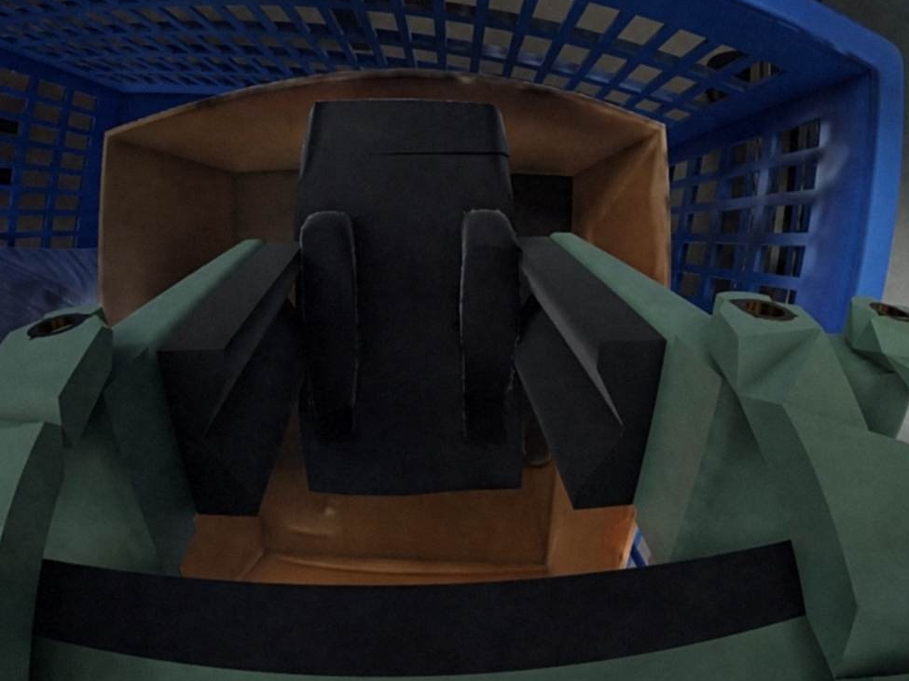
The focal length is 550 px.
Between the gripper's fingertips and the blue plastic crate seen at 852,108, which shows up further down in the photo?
the gripper's fingertips
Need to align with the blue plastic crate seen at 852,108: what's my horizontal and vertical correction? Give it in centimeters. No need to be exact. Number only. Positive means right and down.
27, -7
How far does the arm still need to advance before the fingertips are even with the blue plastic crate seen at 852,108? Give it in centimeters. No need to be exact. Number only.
17
